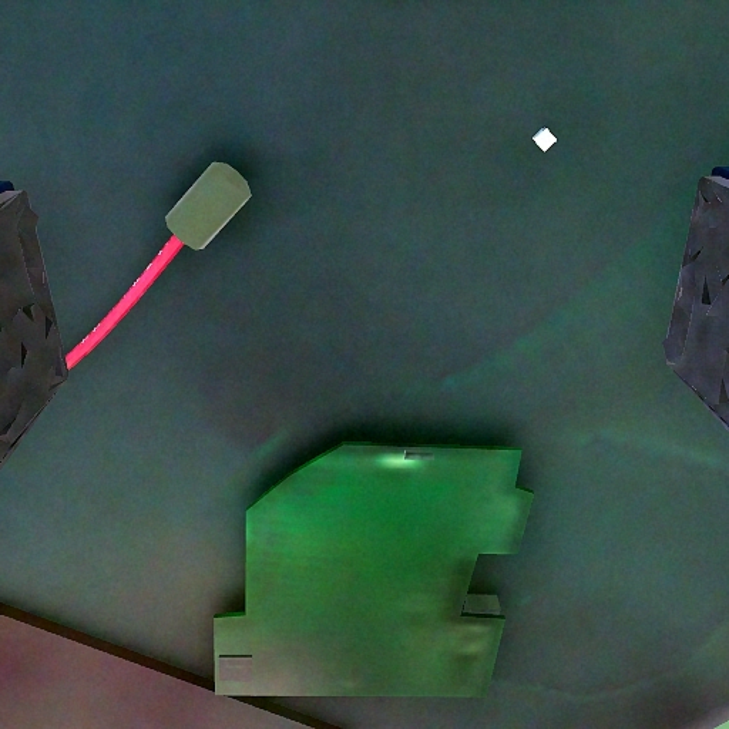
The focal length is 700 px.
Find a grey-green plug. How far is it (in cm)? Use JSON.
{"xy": [212, 212], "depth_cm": 11.3}
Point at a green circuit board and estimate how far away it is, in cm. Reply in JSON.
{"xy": [332, 556], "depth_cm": 15.6}
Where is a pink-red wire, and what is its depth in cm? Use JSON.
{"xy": [110, 318], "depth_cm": 12.8}
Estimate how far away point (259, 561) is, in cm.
15.6
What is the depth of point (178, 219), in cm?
11.4
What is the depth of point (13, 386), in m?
0.08
